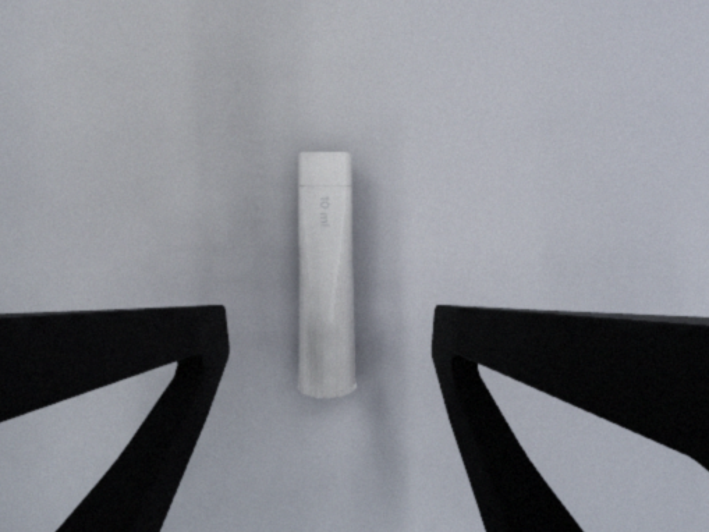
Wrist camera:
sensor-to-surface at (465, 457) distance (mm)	62
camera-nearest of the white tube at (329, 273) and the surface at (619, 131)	white tube at (329, 273)
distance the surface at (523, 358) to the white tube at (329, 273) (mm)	75
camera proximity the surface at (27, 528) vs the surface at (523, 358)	surface at (523, 358)
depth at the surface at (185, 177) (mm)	128
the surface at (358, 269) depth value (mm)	132
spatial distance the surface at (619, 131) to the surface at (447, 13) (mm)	87
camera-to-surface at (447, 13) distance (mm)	130
